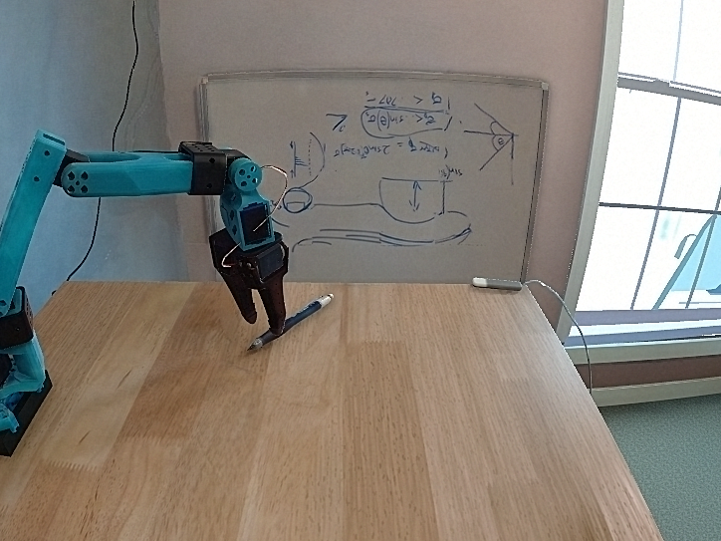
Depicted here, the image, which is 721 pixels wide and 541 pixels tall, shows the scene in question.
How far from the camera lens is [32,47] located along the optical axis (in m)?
0.616

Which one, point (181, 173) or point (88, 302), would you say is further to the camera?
point (88, 302)

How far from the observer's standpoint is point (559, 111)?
4.082 ft

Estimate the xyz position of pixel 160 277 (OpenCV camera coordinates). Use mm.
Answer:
(-484, 15, 1197)

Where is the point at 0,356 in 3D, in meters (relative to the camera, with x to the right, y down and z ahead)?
(-0.306, 0.071, 0.365)

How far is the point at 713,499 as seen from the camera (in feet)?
4.245

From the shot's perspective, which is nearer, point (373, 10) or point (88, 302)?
point (88, 302)

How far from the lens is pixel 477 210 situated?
133.8 centimetres

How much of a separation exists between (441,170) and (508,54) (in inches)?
13.54

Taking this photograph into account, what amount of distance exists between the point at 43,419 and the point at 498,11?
4.020 feet

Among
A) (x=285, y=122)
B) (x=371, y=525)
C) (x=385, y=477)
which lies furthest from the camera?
(x=285, y=122)

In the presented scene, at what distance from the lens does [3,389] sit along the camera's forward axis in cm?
37.0

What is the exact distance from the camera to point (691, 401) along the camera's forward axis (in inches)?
67.88

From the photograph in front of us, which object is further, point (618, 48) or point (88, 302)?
point (618, 48)

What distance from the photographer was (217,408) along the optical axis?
0.435 metres

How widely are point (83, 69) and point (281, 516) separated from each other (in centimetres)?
81.2

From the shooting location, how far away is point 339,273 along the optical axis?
4.579 feet

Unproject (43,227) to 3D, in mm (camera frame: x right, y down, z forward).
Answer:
(-483, -69, 690)

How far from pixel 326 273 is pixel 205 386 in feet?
3.082

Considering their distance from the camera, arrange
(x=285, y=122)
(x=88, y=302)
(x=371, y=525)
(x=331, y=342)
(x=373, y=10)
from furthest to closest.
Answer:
(x=285, y=122), (x=373, y=10), (x=88, y=302), (x=331, y=342), (x=371, y=525)

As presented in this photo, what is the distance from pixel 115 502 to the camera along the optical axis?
0.332 m

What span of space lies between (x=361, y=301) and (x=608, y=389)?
144.8cm

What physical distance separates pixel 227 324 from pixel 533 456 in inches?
13.53
